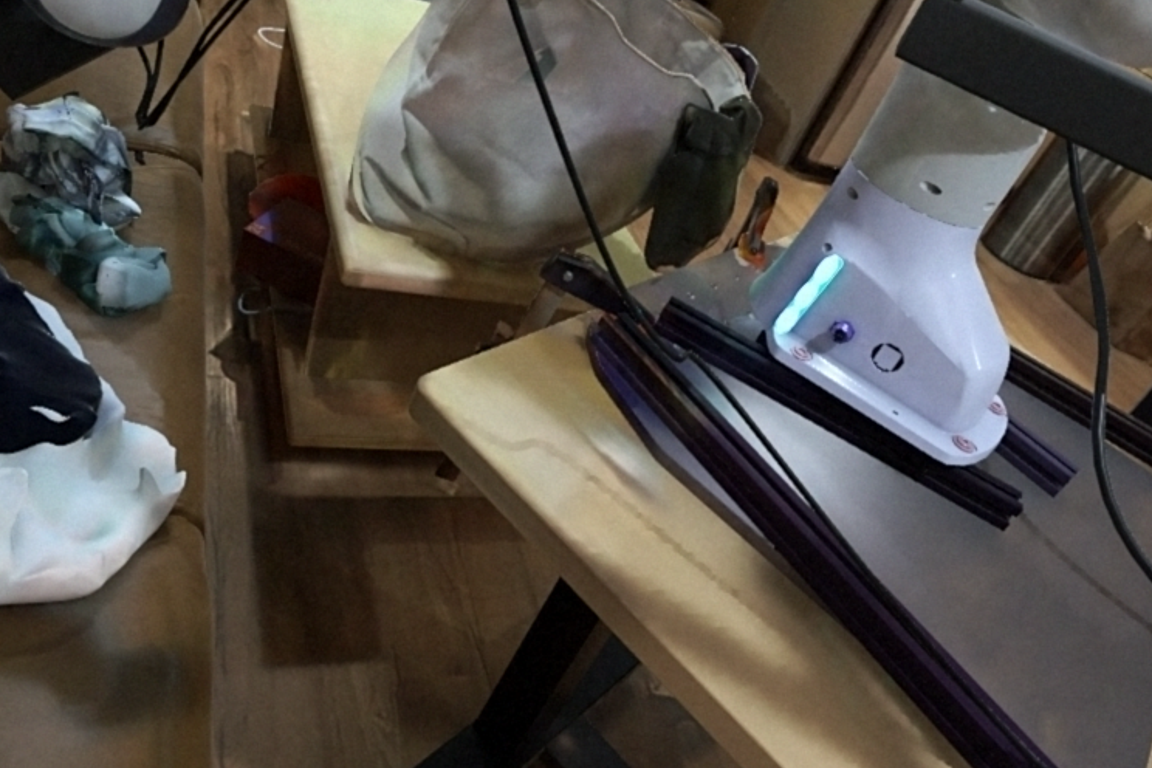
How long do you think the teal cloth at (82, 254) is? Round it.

18 cm

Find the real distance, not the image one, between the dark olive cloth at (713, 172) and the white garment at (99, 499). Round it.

80 cm

